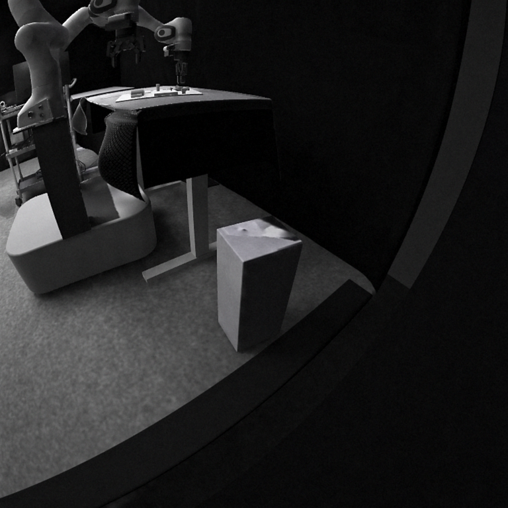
What is the width of the tall rectangular box @ (x=264, y=269) (inches)?

10.0 inches

Depth to the cart @ (x=36, y=178), please. I need it in inches.

72.6 inches

From the cart @ (x=36, y=178), how far is the white board @ (x=173, y=92) (inches)?

77.1 inches

